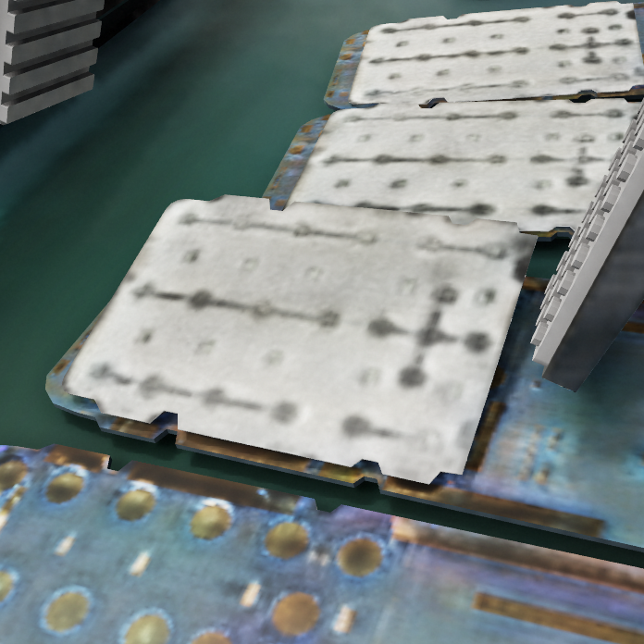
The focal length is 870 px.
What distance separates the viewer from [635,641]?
9.5 centimetres

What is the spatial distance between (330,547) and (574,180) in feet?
0.31

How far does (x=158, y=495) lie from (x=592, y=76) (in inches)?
5.67

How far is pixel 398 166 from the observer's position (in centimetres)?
18.6

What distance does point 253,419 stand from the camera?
13.1 cm

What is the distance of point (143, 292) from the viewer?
0.15m

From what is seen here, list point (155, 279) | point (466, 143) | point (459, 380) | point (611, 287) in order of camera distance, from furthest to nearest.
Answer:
point (466, 143)
point (155, 279)
point (459, 380)
point (611, 287)

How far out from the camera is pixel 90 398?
14.2 cm

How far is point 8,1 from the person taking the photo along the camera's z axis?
0.11 meters

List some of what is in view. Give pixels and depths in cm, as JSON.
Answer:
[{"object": "white dotted rectangle", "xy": [355, 317], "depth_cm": 13.8}]

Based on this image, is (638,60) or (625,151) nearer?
(625,151)

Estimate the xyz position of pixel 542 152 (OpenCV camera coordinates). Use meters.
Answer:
(0.045, -0.035, 0.180)

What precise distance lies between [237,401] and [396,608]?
44 mm

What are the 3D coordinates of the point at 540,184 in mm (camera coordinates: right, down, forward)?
(43, -27, 171)

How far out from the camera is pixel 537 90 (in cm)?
20.4

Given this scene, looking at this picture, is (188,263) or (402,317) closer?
(402,317)

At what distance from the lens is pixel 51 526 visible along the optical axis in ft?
0.40

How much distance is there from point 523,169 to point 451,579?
0.10 meters
